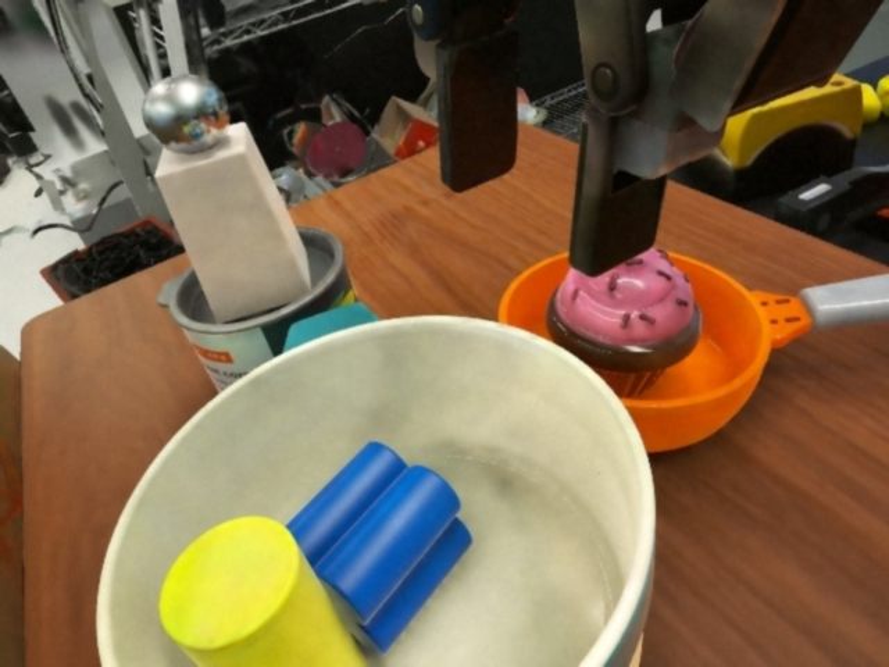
Before I do anything, I need to know how wide the white block at (x=246, y=239) is. I need it in cm. No need to be exact. Answer in JSON.
Answer:
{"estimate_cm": 4}
Give me the range from the camera to the white block at (x=246, y=239). I need it in cm. No need to be exact. Answer in JSON.
Answer:
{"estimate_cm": 21}
What size is the white block at (x=246, y=239) along its longest edge? I need it in cm. No need to be exact. Answer in JSON.
Answer:
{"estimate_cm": 8}
